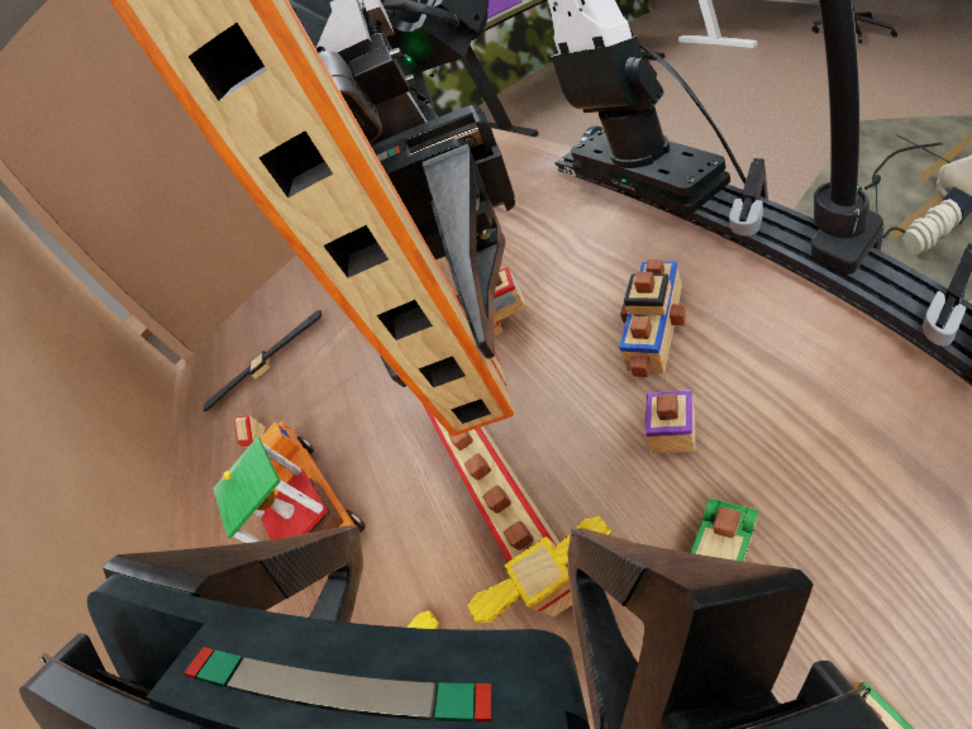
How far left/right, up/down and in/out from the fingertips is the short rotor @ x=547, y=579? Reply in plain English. Approximately 41 mm to the right, 82 mm down and 105 mm forward.
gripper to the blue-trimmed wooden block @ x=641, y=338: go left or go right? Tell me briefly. I'd say right.
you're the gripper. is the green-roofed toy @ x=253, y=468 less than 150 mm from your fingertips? No.
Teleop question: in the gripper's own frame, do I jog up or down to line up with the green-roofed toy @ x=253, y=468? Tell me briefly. Shift down.
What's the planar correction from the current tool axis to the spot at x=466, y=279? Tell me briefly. It's 1 mm to the left and 79 mm up.
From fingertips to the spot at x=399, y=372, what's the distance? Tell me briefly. 72 mm from the fingertips.
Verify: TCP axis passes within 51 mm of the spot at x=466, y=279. No.
